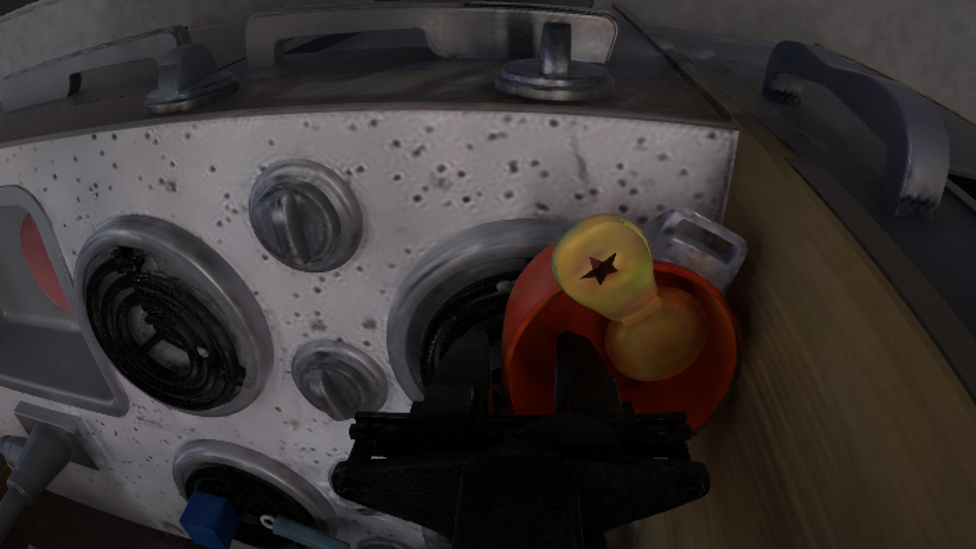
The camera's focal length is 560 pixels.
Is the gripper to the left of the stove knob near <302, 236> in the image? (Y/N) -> N
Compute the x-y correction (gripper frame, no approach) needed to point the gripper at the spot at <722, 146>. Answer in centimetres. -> Move the gripper 7.6 centimetres to the right and 7.2 centimetres up.
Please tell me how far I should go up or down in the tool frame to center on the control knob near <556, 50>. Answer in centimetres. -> You'd move 10.6 centimetres up.
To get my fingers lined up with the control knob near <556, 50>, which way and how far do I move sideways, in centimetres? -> 1.4 centimetres to the right, roughly.
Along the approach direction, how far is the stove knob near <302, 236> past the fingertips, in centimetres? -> 3.8 centimetres forward.
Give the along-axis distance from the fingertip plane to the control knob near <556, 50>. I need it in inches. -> Approx. 3.0 inches.
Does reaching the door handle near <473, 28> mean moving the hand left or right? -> Left, no doubt.
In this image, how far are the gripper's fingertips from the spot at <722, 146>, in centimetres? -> 11.0 centimetres from the fingertips.
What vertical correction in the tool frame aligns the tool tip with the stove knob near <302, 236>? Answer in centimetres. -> Shift 3.5 centimetres up.
